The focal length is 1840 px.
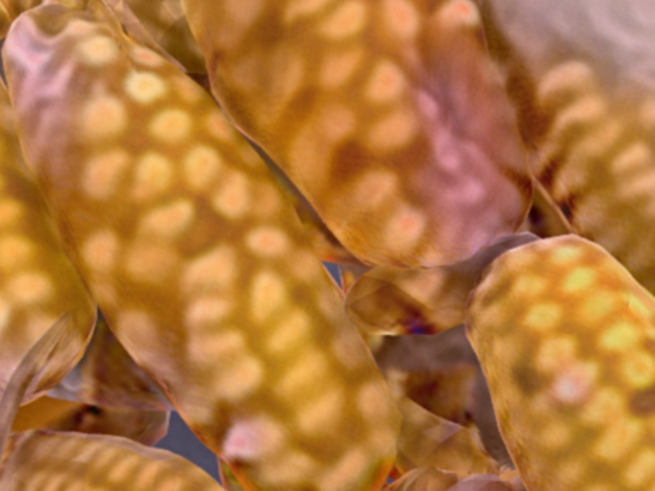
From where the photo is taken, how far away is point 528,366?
8.74 inches

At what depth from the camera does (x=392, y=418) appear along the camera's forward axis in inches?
10.23

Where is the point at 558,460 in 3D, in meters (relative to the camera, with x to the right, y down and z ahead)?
(0.027, 0.025, 0.216)

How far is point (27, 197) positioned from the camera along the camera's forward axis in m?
0.259

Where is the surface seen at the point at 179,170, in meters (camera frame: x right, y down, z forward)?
(-0.020, -0.010, 0.248)

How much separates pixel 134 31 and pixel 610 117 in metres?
0.070

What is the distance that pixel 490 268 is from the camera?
0.238m

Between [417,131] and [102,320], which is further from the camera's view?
[102,320]

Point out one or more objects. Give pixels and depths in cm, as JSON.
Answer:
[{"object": "yellow corn ear", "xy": [609, 353], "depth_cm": 21.6}, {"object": "orange corn ear", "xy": [400, 156], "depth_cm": 24.2}, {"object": "golden corn ear", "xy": [126, 127], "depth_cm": 24.7}]

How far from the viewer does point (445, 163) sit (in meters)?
0.246

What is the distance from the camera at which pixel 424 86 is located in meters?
0.247

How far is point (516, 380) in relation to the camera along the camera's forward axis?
222 mm

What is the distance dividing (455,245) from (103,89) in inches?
2.03

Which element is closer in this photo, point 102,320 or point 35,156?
point 35,156

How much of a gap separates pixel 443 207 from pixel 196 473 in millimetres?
50

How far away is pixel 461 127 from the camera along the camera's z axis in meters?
0.250
